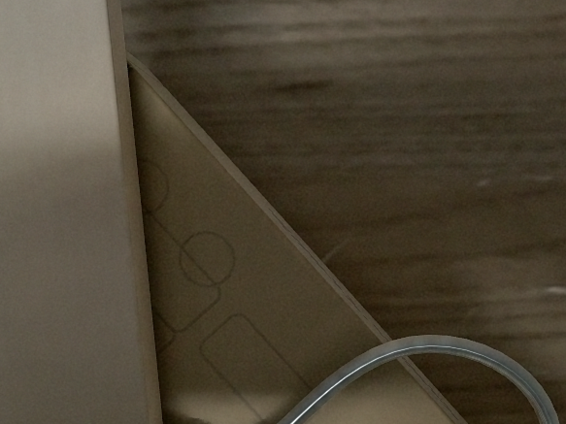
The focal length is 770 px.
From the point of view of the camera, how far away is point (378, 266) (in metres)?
0.209

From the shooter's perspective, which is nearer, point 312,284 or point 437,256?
point 312,284

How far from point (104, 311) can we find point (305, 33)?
4.11 inches

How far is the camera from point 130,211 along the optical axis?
13.0 cm

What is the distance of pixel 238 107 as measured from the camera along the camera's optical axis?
0.672 feet

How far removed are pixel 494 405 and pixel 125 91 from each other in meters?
0.137

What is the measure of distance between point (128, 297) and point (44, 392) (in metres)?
0.022

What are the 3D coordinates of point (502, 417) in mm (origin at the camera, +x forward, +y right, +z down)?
(213, 60, 56)

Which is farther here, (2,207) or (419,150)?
(419,150)

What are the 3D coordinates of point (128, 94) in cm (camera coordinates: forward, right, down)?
(13.7, -2.8, -2.1)

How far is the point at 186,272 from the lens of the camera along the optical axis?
143mm

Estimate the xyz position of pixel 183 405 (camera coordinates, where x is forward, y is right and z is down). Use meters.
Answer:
(0.144, -0.019, 0.036)

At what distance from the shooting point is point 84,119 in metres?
0.127

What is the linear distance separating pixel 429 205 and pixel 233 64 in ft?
0.211

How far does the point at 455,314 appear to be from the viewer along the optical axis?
0.211m

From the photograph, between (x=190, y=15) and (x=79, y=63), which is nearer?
(x=79, y=63)

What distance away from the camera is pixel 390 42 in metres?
0.205

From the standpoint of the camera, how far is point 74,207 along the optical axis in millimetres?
128

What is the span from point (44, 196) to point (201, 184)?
0.094ft

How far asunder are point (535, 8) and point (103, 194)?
133 millimetres

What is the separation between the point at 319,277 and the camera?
0.144 meters
